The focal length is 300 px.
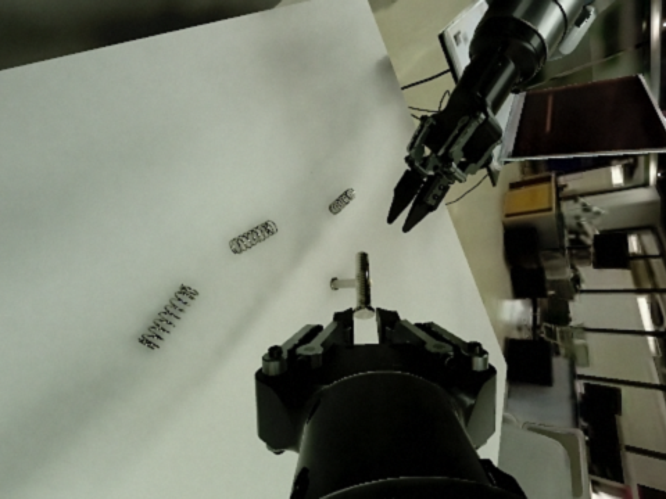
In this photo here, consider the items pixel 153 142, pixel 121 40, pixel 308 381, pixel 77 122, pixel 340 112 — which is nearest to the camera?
pixel 308 381

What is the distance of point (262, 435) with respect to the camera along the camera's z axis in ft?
0.369

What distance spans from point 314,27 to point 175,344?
43.6 cm

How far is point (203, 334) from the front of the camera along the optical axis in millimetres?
267

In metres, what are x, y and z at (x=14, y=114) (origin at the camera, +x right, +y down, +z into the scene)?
(-0.194, -0.083, 0.199)

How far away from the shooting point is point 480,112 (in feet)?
0.797

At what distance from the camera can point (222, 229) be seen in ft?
0.953

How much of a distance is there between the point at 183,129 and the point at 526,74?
0.316 metres

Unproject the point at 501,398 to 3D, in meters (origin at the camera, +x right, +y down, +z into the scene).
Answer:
(0.565, 0.496, 0.951)

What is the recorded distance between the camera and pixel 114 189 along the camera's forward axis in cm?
23.2

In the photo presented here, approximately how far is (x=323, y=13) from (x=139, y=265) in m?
0.434

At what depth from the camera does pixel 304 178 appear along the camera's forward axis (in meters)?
0.377

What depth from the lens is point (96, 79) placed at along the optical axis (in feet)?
0.757

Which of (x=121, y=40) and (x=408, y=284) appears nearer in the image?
(x=121, y=40)

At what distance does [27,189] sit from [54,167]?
21 mm

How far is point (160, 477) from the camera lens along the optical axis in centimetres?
23.4

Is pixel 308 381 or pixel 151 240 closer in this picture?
pixel 308 381
